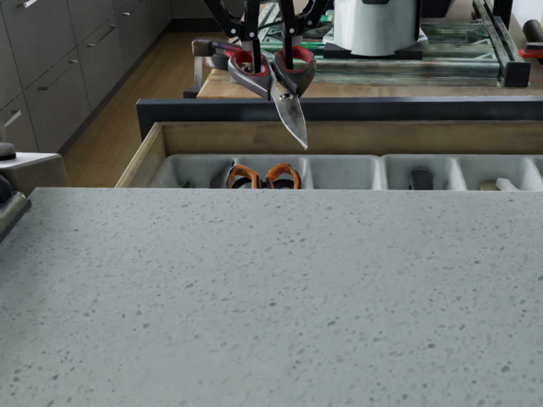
[request] At what distance from the camera does the orange handled scissors at (295, 177) appear?
A) 77 cm
B) 18 cm
C) 37 cm
[reply] A
[request] Give me the range from the camera to the spot at pixel (199, 395).
A) 35 cm
B) 77 cm
[reply] A
[request] Need depth of the red handled scissors at (291, 122) from the camera.
A) 54 cm
B) 34 cm
C) 22 cm
[reply] A
[request] What distance is the spot at pixel (271, 259) from the camera at?
A) 166 cm
B) 46 cm
C) 316 cm
D) 87 cm
[reply] B
[request] Which is closer: the spot at pixel (480, 51), the spot at pixel (38, 104)?
A) the spot at pixel (38, 104)
B) the spot at pixel (480, 51)
[reply] B
[request] The spot at pixel (150, 196) — depth?
A) 55 cm
B) 28 cm
[reply] A
[request] Which would the camera see as farther away: the spot at pixel (261, 36) or the spot at pixel (416, 319)?
A) the spot at pixel (416, 319)
B) the spot at pixel (261, 36)
[reply] B
